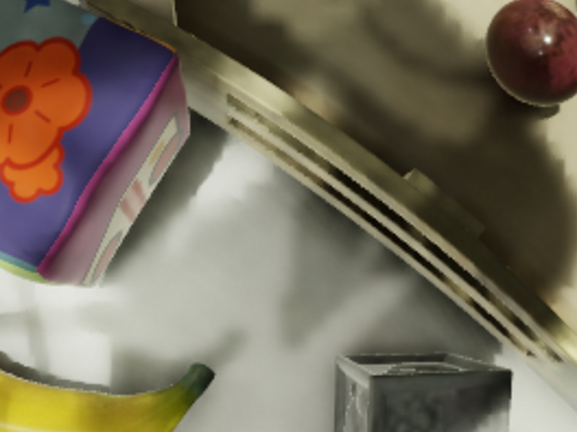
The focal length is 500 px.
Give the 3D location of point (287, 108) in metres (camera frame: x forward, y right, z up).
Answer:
(0.159, 0.000, 0.035)

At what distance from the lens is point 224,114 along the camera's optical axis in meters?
0.190

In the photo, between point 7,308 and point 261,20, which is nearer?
point 7,308

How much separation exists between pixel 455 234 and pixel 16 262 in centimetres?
13.4

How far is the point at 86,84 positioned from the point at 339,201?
0.108 metres

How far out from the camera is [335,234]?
0.209m

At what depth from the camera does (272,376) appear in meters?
0.196

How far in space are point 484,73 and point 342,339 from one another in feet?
0.475

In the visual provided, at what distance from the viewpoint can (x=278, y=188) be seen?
20.9 cm

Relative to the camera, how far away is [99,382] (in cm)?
18.6

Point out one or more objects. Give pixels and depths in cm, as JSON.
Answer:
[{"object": "dark grey block", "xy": [431, 415], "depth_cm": 15.0}]

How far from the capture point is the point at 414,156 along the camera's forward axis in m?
0.213

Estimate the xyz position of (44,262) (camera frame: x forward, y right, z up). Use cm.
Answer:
(11.8, -6.3, -1.0)

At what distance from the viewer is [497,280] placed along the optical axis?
15.9 cm

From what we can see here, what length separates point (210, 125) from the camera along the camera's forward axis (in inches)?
8.25

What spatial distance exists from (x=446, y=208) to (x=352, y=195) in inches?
1.40
